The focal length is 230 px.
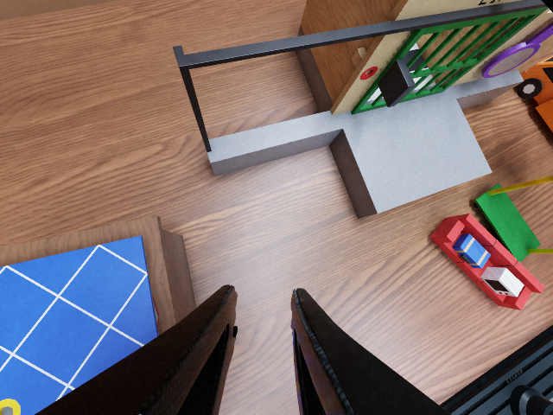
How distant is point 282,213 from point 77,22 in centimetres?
41.6

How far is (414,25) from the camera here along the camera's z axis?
0.192 m

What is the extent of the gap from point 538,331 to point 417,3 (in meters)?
0.500

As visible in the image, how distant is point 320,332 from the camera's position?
0.198ft

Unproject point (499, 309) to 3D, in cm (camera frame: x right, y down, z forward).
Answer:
(34.7, 15.9, 36.3)

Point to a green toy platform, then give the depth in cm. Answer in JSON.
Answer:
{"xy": [495, 202], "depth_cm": 38.0}

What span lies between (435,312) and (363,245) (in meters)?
0.146

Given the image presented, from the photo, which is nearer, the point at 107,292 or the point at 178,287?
the point at 107,292

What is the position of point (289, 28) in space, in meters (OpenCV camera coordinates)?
(0.023, -0.311, 0.404)

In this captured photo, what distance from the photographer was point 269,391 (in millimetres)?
293

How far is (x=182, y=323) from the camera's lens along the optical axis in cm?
6.3

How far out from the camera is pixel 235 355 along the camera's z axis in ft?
0.969

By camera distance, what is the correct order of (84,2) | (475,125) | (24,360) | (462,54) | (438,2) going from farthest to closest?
(475,125), (84,2), (462,54), (438,2), (24,360)

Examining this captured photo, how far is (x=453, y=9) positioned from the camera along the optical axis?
0.655 ft

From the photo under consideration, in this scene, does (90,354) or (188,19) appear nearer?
(90,354)

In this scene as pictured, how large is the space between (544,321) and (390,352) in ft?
0.896

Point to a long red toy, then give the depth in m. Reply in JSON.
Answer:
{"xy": [449, 237], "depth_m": 0.331}

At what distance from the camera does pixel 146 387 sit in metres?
0.040

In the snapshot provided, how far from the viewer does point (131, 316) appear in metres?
0.178
